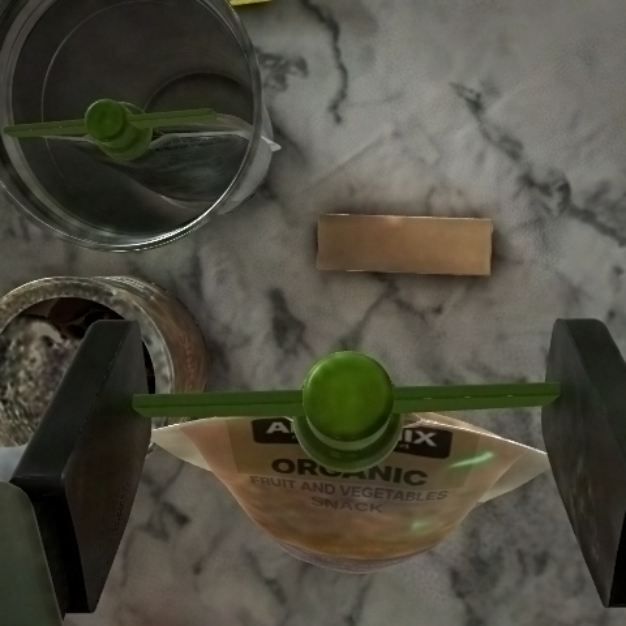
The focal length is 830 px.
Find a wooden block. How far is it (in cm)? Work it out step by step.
Pixel: (397, 239)
Opposite edges: (317, 241), (491, 247)
Size in pixels = √((491 − 317)² + (247 − 241)²) = 174 px
True size ≈ 7.6 cm
Distance = focal length × true size ÷ size in pixels = 830 × 7.6 ÷ 174 = 36.3 cm
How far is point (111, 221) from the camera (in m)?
0.30
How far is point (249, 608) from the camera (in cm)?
39.7
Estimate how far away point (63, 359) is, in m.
0.36
